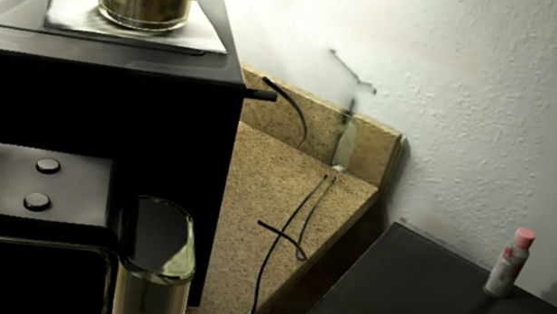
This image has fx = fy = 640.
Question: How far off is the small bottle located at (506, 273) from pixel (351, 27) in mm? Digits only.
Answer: 415

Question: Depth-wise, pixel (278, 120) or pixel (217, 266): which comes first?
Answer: pixel (217, 266)

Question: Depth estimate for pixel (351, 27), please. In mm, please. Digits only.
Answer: 985

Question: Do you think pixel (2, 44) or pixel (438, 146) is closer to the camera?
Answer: pixel (2, 44)

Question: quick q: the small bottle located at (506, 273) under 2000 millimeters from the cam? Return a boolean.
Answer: True

